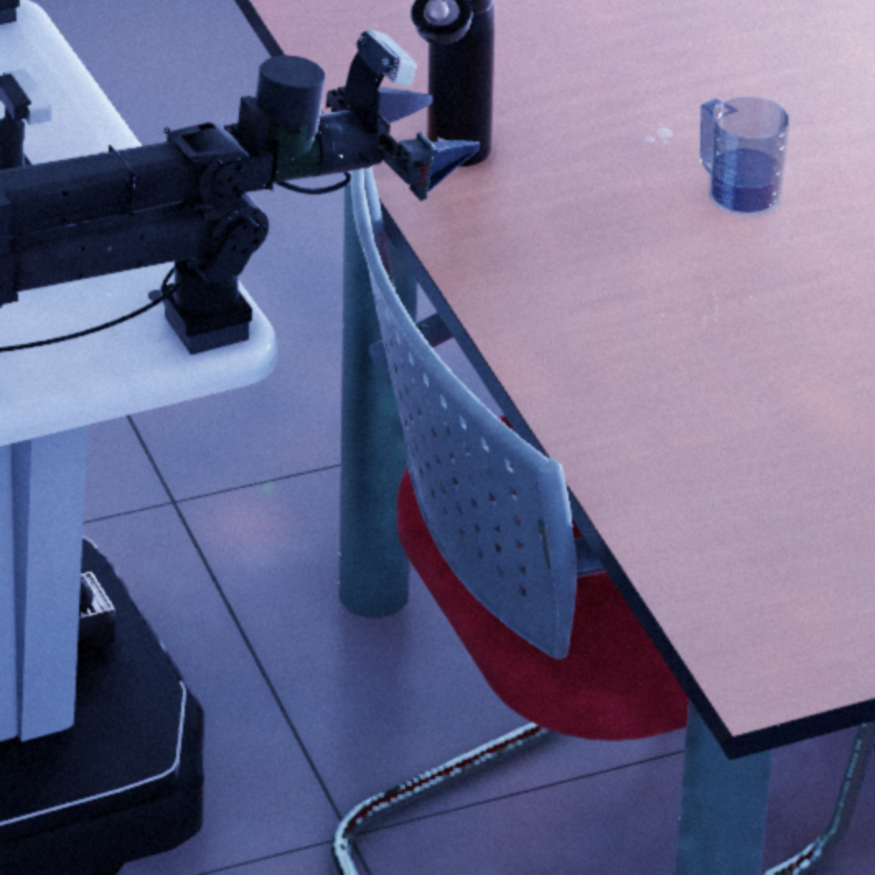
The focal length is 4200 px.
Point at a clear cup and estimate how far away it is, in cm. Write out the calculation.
Position in the image: (745, 188)
Endpoints: (744, 95), (744, 217)
Size in the image = 217 - 95 = 122 px
Actual size ≈ 12.1 cm
Distance from the camera = focal length * actual size / size in the image = 4200 * 12.1 / 122 = 416.6 cm
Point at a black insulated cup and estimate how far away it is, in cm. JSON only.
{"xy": [472, 9], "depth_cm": 410.0}
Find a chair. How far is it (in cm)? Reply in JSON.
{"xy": [547, 653], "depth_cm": 399.0}
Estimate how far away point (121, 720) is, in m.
4.475
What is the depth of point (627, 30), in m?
4.458
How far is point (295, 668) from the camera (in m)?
4.754
